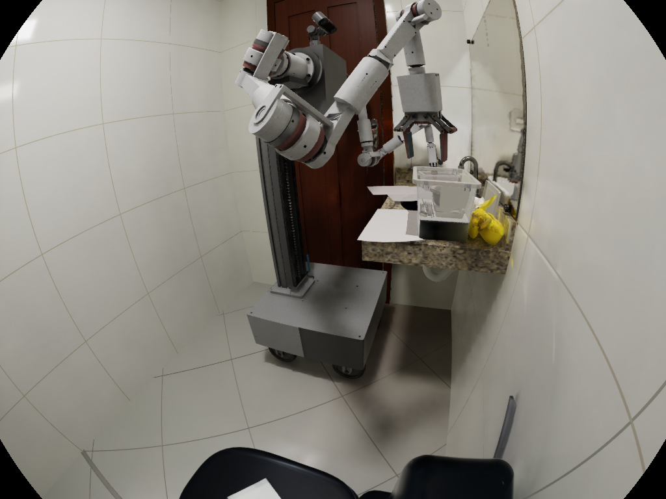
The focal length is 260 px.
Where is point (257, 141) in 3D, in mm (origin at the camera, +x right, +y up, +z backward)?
(-324, 461, -1036)

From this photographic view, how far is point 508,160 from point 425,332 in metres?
1.181

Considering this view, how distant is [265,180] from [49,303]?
116.9 cm

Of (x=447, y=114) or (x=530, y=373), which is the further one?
(x=447, y=114)

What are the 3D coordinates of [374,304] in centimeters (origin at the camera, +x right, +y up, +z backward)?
(19.3, -25.3, -118.8)

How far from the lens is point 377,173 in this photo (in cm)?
145.7

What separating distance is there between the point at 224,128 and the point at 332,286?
4.383 feet

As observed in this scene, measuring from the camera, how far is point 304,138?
354 mm

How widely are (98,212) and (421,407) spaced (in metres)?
1.782

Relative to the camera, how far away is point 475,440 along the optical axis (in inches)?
21.03

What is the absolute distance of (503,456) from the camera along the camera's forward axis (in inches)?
13.43

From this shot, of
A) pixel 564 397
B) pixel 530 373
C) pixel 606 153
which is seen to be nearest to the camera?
pixel 606 153

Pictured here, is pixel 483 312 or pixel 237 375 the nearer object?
pixel 483 312

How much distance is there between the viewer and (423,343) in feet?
4.686

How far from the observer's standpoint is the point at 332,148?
15.87 inches

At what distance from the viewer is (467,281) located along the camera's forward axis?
1.196 m

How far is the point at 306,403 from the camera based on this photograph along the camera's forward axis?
112.1 centimetres
